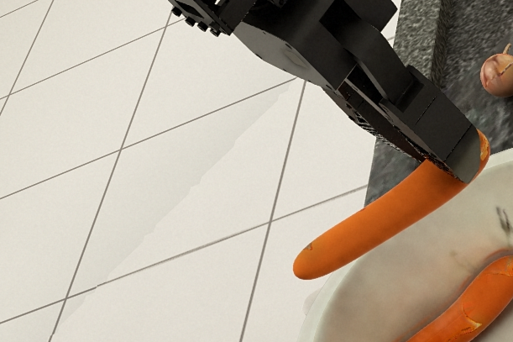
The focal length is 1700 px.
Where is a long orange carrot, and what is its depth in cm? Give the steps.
Position in the image: (468, 318)
Endpoints: (450, 306), (477, 335)
Size in pixels = sqrt((477 - 450)^2 + (335 - 306)^2) = 40 px
Actual size ≈ 2.6 cm
Distance = focal length * actual size / size in pixels = 1700 * 2.6 / 40 = 110.5 cm
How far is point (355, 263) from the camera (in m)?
1.104
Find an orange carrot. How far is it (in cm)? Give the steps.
Position in the image: (416, 202)
Endpoints: (299, 278), (488, 143)
Size in pixels = sqrt((488 - 299)^2 + (278 - 143)^2) = 232 px
Actual size ≈ 13.5 cm
Distance = focal length * actual size / size in pixels = 1700 * 13.5 / 232 = 98.9 cm
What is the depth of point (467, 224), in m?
1.126
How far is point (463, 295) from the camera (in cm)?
112.7
